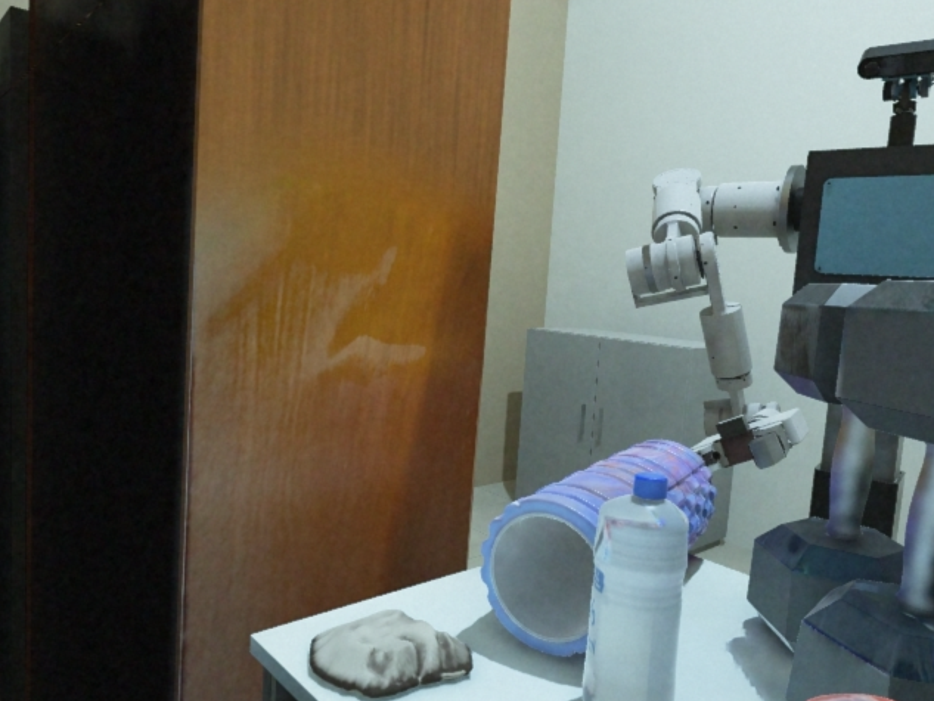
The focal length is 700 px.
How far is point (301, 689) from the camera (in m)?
0.529
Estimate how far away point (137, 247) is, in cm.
88.8
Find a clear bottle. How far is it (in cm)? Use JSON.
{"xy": [651, 619], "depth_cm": 48.7}
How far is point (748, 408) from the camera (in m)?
1.270
